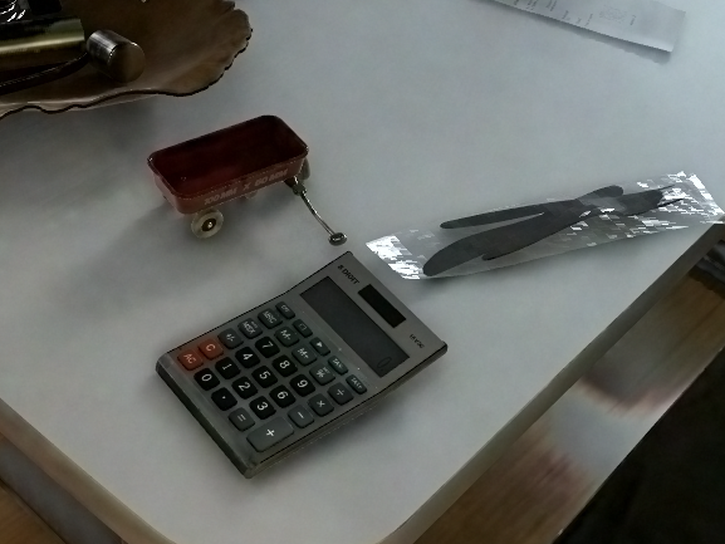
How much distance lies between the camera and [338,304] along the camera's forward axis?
0.705 meters

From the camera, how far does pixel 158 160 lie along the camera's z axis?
2.467ft

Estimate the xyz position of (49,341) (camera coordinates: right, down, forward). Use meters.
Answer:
(-0.185, 0.041, 0.684)

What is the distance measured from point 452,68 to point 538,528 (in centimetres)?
77.2

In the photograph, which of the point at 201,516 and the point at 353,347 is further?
the point at 353,347

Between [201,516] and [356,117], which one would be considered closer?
[201,516]

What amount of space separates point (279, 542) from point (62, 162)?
33.4cm

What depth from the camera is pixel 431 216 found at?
0.797 metres

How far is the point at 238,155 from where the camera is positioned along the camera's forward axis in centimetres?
78.5

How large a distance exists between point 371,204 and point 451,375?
0.522ft

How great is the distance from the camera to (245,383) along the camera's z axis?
658 millimetres

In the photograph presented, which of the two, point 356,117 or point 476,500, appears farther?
point 476,500

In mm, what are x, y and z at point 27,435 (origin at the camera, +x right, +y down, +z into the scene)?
(-189, 92, 649)

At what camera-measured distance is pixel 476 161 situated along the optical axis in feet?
2.773

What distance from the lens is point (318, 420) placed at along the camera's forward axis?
646mm

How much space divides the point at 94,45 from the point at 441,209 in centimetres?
27.6

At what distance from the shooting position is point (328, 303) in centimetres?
70.6
